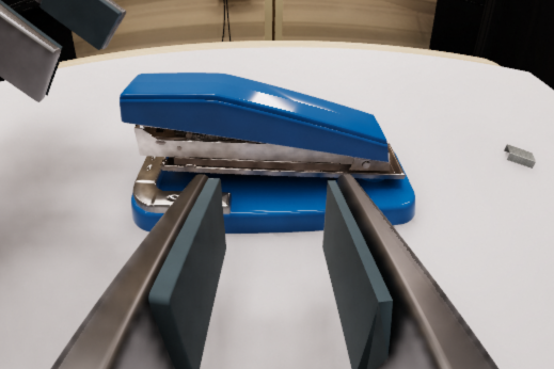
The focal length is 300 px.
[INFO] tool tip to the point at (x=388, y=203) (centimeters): 6.8
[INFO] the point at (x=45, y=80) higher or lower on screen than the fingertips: higher
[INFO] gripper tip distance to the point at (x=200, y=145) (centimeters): 5.7
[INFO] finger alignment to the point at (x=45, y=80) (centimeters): 7.4 left and 3.9 up
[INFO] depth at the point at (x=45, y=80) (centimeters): 7.4
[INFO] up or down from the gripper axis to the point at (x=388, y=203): down
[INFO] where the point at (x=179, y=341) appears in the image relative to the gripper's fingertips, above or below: below
